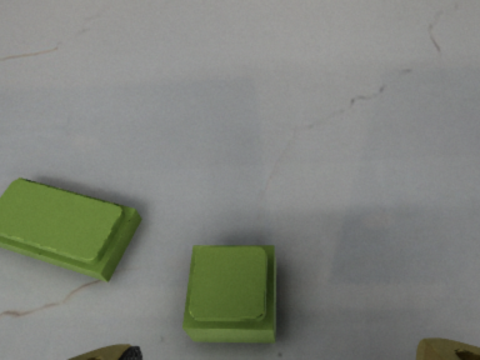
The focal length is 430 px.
[INFO] the small green toy brick at 238,299 width across (m): 0.033
[INFO] depth at the small green toy brick at 238,299 (m): 0.148
[INFO] camera depth of the long green toy brick at 75,233 (m): 0.179
